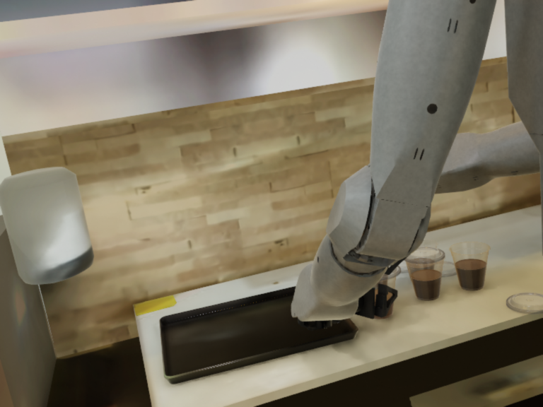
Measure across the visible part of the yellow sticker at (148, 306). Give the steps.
Physical size ≈ 10.9 cm
Opposite edges: (134, 310), (175, 300)
Size in the image = √((175 - 134)² + (310 - 300)²) = 42 px
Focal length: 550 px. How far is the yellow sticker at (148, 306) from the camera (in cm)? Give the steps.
Depth = focal length · physical size / size in the image = 550 · 10.9 / 42 = 142.7 cm
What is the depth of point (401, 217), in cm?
63.8
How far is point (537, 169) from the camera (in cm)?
102.3
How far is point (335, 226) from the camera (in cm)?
70.4
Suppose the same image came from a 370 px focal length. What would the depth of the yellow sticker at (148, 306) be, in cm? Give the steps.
Depth = focal length · physical size / size in the image = 370 · 10.9 / 42 = 96.0 cm
